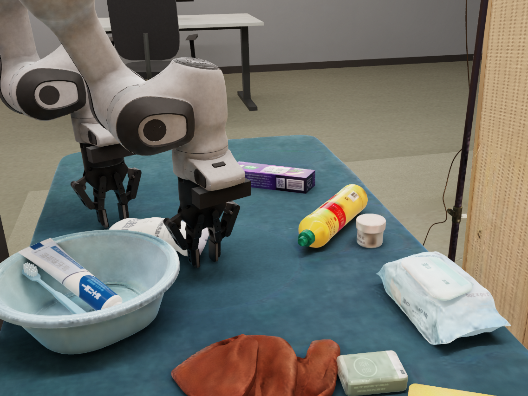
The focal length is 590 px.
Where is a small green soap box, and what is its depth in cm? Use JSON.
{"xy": [388, 377], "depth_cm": 71.7}
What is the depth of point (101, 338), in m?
0.788
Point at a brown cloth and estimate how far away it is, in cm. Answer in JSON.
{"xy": [233, 367], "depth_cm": 72.1}
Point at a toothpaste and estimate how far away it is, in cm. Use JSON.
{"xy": [40, 255], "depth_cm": 89.1}
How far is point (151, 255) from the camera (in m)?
0.931
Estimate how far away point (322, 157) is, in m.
1.547
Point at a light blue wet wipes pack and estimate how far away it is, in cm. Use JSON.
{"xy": [426, 288], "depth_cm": 82.5}
